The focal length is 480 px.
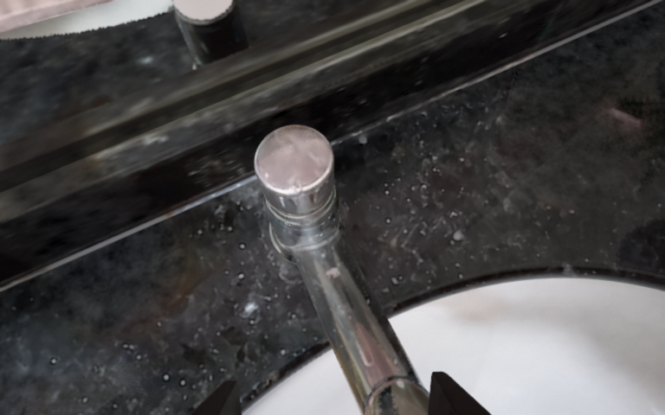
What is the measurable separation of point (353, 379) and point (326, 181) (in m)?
0.074

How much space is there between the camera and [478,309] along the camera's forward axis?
0.304m

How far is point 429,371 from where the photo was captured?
342 mm

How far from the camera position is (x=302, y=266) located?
0.219 meters

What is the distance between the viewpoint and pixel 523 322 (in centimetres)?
32.0

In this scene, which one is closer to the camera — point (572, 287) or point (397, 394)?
point (397, 394)

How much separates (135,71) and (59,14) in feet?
0.156

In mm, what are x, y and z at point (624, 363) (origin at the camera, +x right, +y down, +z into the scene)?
(195, 104, 320)

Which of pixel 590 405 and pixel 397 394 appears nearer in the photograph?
pixel 397 394

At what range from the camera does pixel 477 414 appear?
0.085 m

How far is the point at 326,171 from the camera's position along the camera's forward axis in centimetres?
18.2

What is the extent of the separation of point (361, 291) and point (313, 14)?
0.396ft

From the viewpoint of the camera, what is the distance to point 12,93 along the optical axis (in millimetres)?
174

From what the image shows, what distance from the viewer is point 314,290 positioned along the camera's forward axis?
0.207m

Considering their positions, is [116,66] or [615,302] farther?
[615,302]

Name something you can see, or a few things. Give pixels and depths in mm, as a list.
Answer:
- chrome tap [287,158]: 184 mm

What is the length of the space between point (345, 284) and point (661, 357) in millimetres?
238

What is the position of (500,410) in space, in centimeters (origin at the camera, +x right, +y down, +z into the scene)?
(12.3, 14.9, 35.2)
